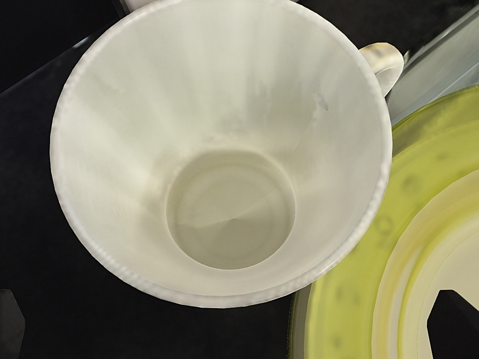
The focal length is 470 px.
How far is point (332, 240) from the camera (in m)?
0.13
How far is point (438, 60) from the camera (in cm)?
33.0
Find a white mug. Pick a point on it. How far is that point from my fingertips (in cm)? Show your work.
Where the fingertips would meet: at (225, 305), depth ≈ 11.2 cm
White mug: at (196, 204), depth ≈ 24.0 cm
Forward = object depth − fingertip depth = 24.0 − 11.2 = 12.8 cm
Right of the fingertips ≈ -1.9 cm
Down from the fingertips ≈ -1.7 cm
Straight-line distance = √(forward² + right² + down²) = √(12.8² + (-1.9)² + (-1.7)²) = 13.1 cm
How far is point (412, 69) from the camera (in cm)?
30.1
